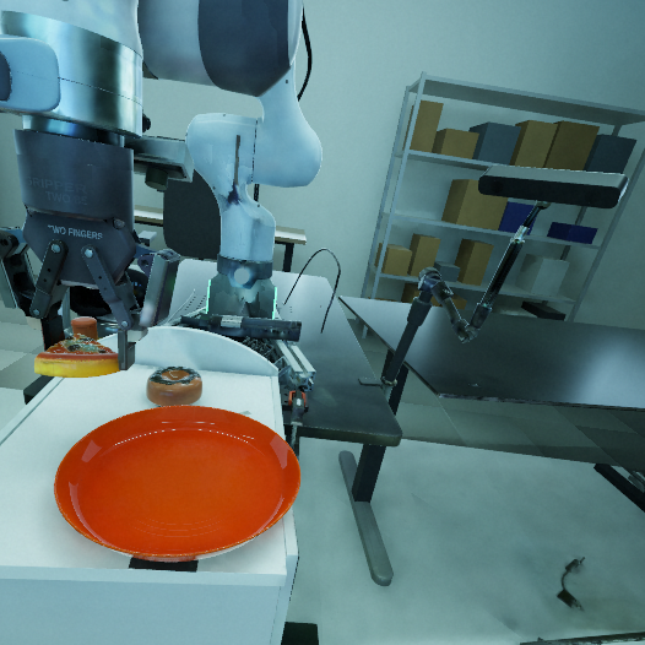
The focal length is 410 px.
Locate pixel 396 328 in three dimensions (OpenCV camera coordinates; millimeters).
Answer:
(217, 31, 1271)

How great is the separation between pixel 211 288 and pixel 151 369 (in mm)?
400

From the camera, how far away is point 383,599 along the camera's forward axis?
110.6 centimetres

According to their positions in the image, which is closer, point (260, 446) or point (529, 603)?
point (260, 446)

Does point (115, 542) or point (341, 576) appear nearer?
point (115, 542)

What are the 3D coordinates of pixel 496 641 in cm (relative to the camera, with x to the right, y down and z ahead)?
(47.4, 88.5, 105.0)

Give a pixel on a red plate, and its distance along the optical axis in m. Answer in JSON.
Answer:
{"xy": [128, 471], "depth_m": 0.303}

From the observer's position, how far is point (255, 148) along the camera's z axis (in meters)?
0.765

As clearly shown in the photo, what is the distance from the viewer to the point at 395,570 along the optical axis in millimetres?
1212

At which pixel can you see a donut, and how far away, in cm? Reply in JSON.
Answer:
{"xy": [163, 385], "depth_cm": 40.7}

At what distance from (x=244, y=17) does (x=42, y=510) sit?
365 millimetres

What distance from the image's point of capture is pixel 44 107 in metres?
0.241

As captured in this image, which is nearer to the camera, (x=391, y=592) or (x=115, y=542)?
(x=115, y=542)

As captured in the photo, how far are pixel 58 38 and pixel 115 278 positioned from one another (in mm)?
144

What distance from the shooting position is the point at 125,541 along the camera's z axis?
0.791 ft

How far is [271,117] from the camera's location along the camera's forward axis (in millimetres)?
747

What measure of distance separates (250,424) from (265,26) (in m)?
0.310

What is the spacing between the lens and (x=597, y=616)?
3.943 ft

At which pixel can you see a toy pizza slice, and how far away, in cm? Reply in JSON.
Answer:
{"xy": [82, 356], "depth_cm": 31.1}

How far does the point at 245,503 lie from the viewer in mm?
295
